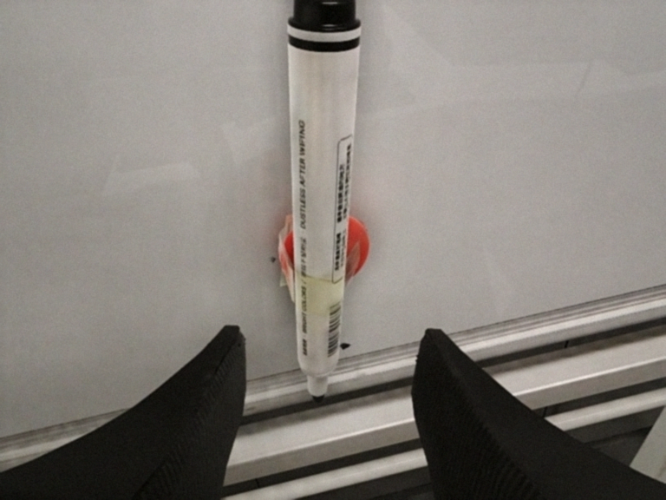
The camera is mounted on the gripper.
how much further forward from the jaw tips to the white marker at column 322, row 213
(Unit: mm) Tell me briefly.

Something like 8 mm.

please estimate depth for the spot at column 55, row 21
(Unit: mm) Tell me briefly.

About 108 mm.

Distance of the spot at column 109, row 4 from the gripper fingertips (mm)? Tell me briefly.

Looks like 100 mm.

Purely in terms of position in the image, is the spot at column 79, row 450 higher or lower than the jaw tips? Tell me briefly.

In the image, the spot at column 79, row 450 appears lower than the jaw tips.

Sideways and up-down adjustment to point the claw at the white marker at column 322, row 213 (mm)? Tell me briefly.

3 mm left and 37 mm up, roughly.

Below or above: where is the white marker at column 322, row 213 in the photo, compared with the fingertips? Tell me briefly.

The white marker at column 322, row 213 appears above the fingertips in the photo.

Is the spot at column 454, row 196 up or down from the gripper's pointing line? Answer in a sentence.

Move up.

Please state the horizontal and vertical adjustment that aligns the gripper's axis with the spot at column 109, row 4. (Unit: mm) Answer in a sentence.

Go 51 mm left and 85 mm up.

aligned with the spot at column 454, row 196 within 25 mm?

no

